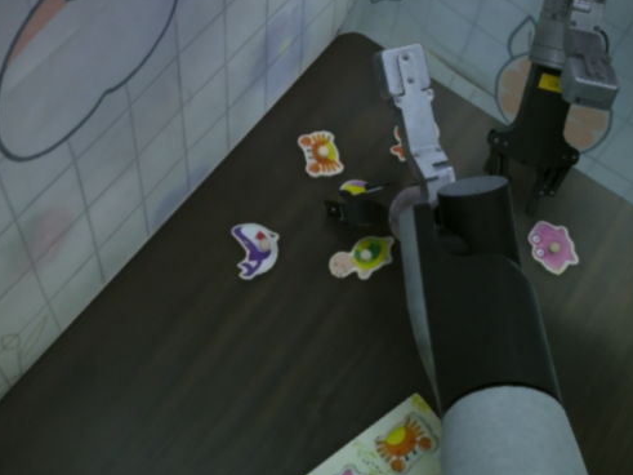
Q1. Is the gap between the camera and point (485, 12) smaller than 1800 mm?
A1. Yes

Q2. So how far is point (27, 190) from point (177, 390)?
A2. About 267 mm, straight-line.

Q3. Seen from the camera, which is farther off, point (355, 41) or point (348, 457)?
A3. Point (355, 41), by depth.

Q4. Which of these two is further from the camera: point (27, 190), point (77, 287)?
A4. Point (77, 287) is deeper.

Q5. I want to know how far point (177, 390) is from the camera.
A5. Its depth is about 854 mm.

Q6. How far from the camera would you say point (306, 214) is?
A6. About 962 mm.

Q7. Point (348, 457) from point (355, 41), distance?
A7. The distance is about 512 mm.

